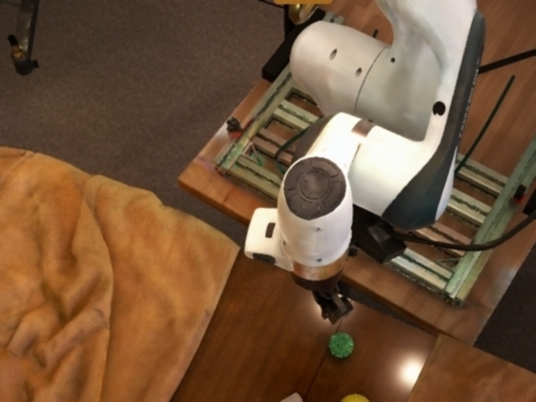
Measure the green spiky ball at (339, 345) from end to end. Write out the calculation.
True size: about 4.0 cm
Edges: (328, 345), (353, 345)
Apparent size = 353 - 328 = 25 px
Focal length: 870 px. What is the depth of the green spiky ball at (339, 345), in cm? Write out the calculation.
Depth = focal length * true size / apparent size = 870 * 4.0 / 25 = 139.2 cm
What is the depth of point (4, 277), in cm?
146.4
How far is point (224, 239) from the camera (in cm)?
149.5
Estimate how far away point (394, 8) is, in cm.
99.3
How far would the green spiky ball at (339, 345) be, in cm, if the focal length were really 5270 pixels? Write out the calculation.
Depth = focal length * true size / apparent size = 5270 * 4.0 / 25 = 843.2 cm
